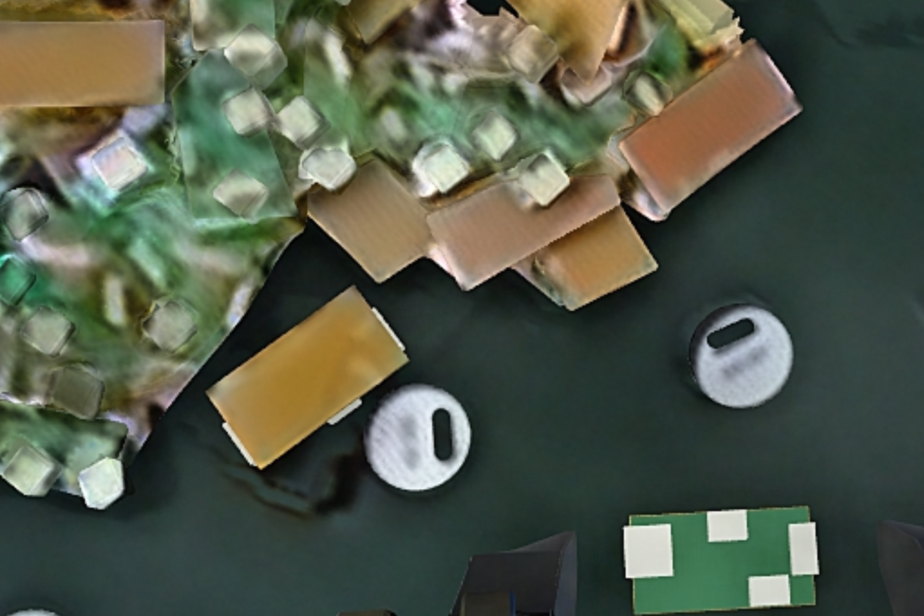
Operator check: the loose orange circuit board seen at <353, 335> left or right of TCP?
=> left
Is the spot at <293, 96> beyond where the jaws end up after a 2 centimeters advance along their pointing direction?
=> no
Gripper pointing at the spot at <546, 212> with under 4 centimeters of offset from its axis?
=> no
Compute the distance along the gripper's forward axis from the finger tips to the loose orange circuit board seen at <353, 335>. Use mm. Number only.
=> 10
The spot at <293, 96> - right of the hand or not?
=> no
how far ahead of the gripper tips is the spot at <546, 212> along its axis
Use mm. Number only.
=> 13
